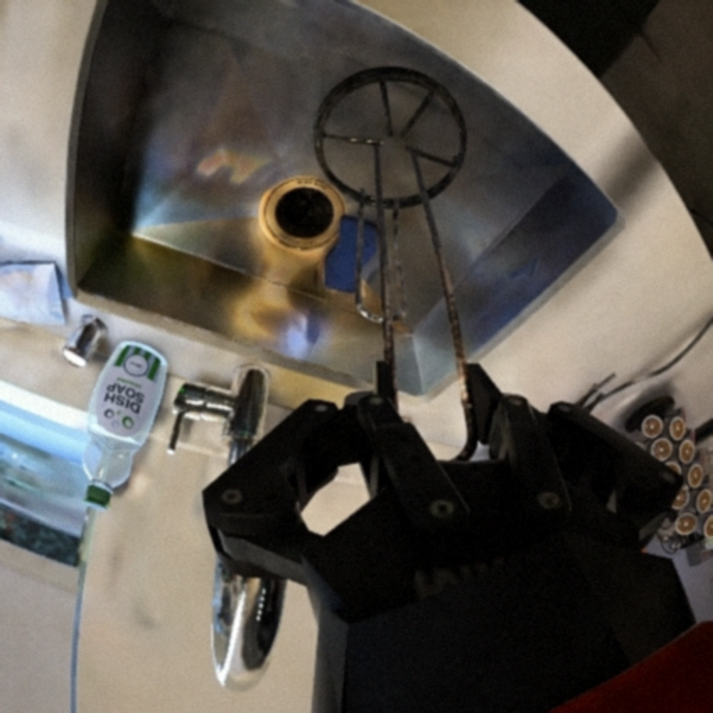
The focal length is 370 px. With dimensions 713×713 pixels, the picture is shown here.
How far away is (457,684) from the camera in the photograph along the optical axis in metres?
0.028

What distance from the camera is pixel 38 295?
34.4 cm

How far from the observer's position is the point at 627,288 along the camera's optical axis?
38.7 cm

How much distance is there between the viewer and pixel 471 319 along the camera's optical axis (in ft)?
1.798

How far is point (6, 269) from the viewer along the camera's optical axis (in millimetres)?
299

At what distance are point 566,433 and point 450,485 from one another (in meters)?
0.066

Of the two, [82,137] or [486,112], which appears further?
[486,112]

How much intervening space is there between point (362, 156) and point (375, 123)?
0.050 metres

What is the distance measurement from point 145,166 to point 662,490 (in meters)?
0.594

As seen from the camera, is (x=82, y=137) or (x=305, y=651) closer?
(x=82, y=137)

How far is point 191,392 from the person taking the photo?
0.427 m

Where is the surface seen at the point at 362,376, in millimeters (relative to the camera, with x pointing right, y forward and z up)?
(10, 563, -31)

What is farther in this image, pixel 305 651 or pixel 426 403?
pixel 426 403

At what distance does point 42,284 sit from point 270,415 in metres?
0.387

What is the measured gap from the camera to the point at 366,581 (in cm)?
6.0

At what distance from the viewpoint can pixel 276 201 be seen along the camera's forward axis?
485 millimetres

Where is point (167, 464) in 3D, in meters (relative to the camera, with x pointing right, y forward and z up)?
(-0.262, 0.447, -0.150)
